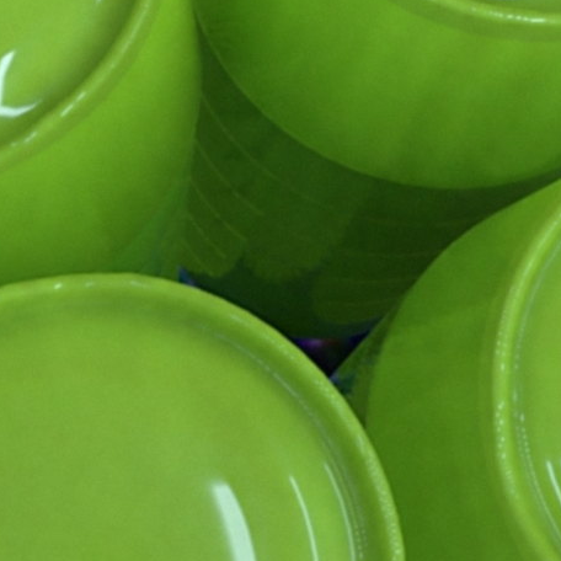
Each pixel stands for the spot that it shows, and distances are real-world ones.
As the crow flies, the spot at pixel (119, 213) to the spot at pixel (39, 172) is 4 cm.
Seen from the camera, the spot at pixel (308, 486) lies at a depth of 23 cm.
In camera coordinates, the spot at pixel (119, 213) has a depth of 28 cm.
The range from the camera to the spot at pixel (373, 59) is 26 cm.
